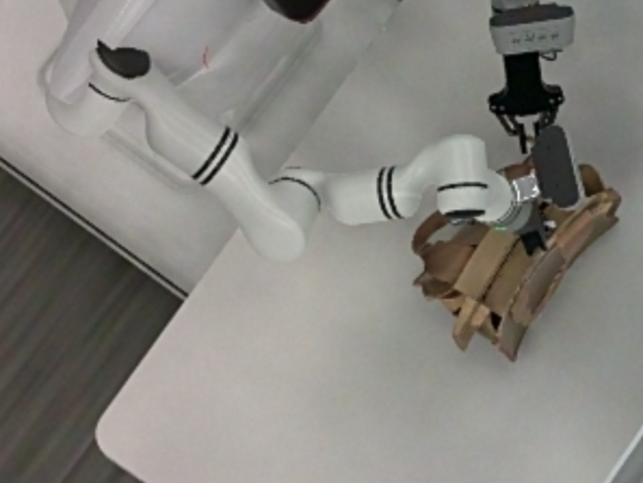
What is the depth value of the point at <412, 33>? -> Looks like 4.66 m.
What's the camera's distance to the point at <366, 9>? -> 5.12 m from the camera.
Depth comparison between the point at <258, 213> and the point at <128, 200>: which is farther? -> The more distant is the point at <128, 200>.
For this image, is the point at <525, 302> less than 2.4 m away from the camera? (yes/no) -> No.
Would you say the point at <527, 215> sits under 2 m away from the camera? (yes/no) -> No.
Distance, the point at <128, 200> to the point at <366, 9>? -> ~0.42 m
